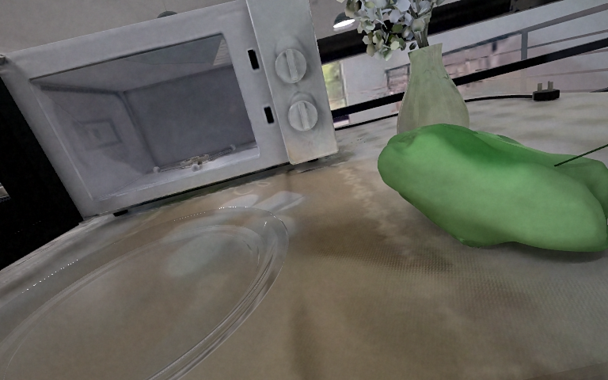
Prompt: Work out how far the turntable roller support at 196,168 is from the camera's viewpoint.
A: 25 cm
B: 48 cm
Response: B

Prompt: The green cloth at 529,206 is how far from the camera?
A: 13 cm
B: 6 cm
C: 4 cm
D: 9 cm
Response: A

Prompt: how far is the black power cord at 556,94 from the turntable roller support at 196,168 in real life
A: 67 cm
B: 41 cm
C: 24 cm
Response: A

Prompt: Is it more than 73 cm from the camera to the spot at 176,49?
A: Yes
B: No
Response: B

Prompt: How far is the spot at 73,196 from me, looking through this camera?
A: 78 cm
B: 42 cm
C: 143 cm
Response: B

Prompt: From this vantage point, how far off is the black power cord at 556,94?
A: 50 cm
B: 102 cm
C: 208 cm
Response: A

